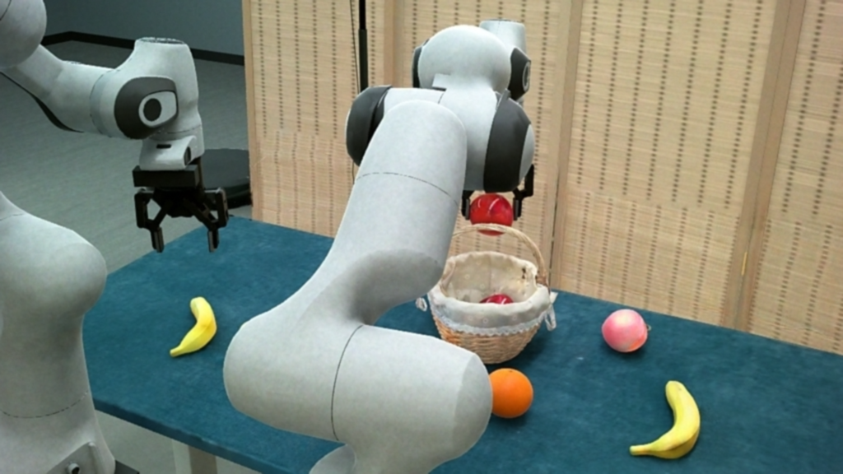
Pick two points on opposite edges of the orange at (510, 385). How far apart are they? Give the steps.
Real size ≈ 7.3 cm
Edge pixels: (509, 368), (513, 417)
Size in pixels = √((513 - 509)² + (417 - 368)²) = 49 px
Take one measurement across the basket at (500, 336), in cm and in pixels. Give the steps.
Real size ≈ 23.9 cm
Edge pixels: (461, 227), (516, 355)
Size in pixels = √((516 - 461)² + (355 - 227)²) = 139 px
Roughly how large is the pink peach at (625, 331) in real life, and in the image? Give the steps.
Real size ≈ 7.2 cm
Edge pixels: (610, 315), (640, 346)
Size in pixels = √((640 - 610)² + (346 - 315)²) = 43 px
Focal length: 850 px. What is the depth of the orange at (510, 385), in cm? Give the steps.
Distance from the camera = focal length × real size / size in pixels = 850 × 7.3 / 49 = 126.6 cm
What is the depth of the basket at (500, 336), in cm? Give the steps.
Distance from the camera = focal length × real size / size in pixels = 850 × 23.9 / 139 = 146.2 cm
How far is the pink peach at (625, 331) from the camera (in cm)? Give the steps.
Distance from the camera = focal length × real size / size in pixels = 850 × 7.2 / 43 = 142.3 cm
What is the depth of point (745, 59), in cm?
184.9
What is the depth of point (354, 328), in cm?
77.5
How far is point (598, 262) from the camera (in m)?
2.225
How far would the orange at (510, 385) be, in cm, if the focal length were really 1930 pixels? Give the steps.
Distance from the camera = focal length × real size / size in pixels = 1930 × 7.3 / 49 = 287.5 cm
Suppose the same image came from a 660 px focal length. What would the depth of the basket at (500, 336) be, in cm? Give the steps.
Distance from the camera = focal length × real size / size in pixels = 660 × 23.9 / 139 = 113.5 cm
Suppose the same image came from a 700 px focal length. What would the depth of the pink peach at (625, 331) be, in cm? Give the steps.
Distance from the camera = focal length × real size / size in pixels = 700 × 7.2 / 43 = 117.2 cm
